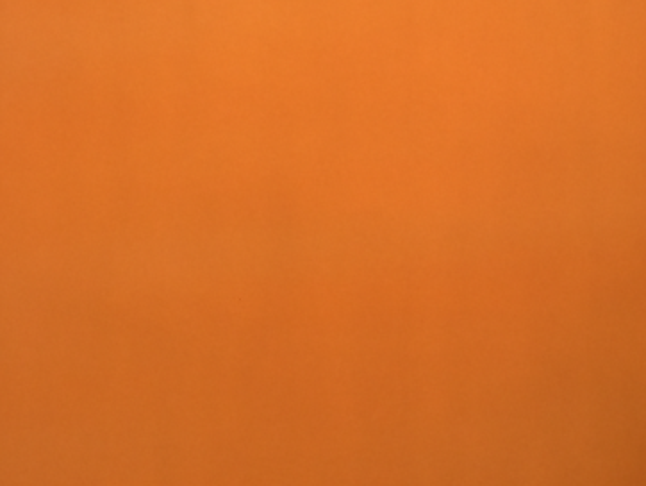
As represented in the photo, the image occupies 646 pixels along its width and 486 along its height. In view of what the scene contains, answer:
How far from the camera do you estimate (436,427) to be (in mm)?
41

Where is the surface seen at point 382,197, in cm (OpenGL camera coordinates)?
(0.2, 0.2, -4.2)

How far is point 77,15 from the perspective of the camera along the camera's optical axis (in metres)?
0.04

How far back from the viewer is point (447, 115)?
0.139ft

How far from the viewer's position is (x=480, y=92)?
0.04 m

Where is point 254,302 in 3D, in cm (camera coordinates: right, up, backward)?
(-0.2, -0.2, -4.2)

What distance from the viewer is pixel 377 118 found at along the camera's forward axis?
42mm

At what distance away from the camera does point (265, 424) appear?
0.04m

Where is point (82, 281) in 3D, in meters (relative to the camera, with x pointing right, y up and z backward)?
(-0.008, -0.001, -0.043)

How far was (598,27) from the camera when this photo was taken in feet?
0.14

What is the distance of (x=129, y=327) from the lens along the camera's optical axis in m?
0.04

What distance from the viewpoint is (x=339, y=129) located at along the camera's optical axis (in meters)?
0.04
